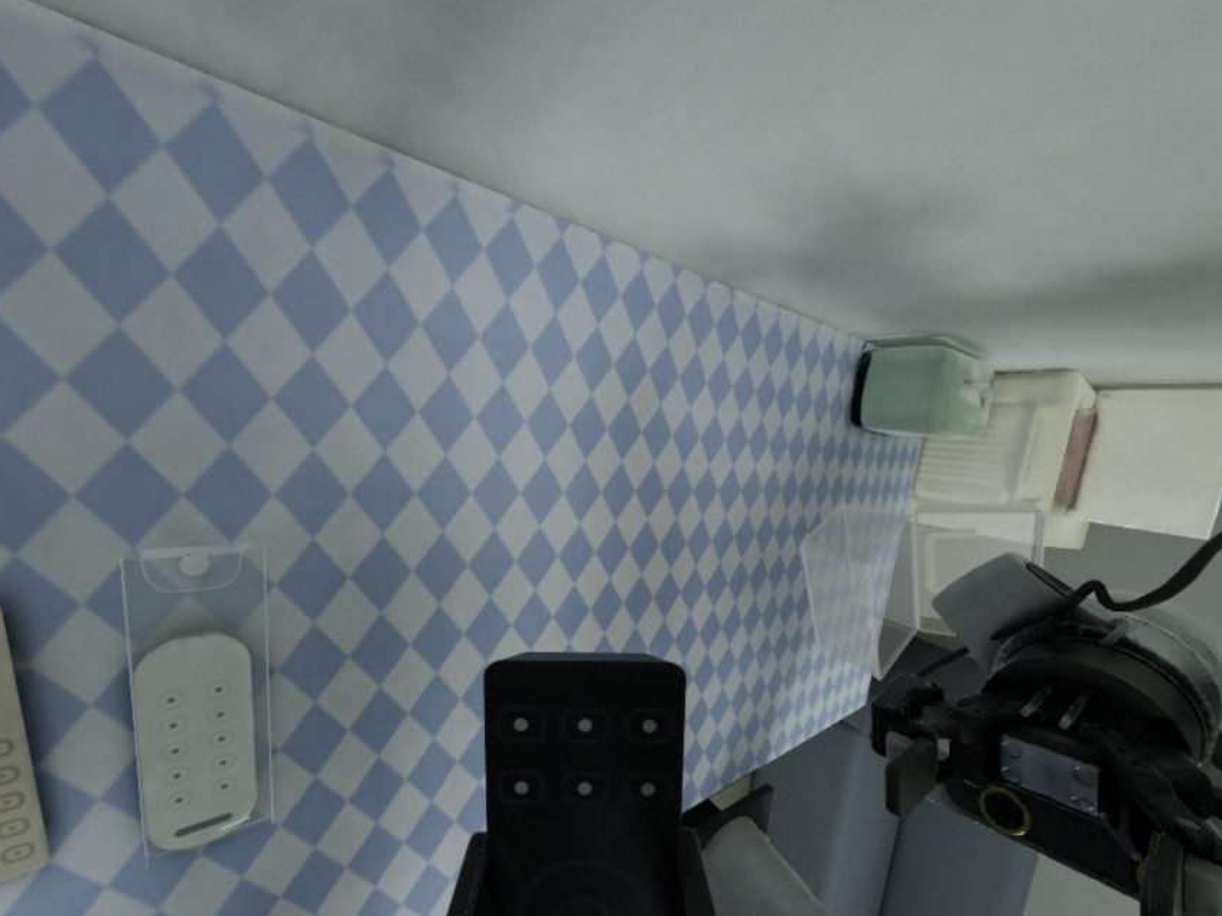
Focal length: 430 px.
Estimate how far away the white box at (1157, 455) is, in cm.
62.1
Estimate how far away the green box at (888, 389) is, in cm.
57.2
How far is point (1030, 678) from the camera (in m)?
0.237
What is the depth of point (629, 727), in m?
0.095
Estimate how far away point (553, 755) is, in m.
0.096
